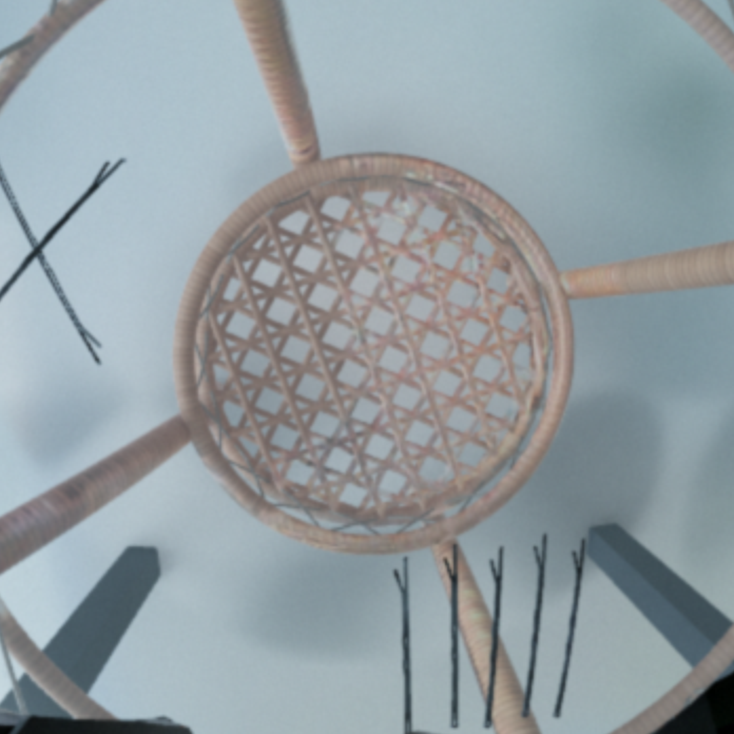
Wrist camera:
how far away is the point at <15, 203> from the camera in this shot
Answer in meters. About 0.102 meters.
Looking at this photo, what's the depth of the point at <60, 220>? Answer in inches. About 4.0 inches.
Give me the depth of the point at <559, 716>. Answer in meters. About 0.125 meters.
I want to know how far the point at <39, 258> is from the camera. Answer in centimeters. About 10.4 centimeters.
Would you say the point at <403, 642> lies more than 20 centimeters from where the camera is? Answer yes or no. No.
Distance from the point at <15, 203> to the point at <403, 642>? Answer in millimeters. About 135 millimeters.
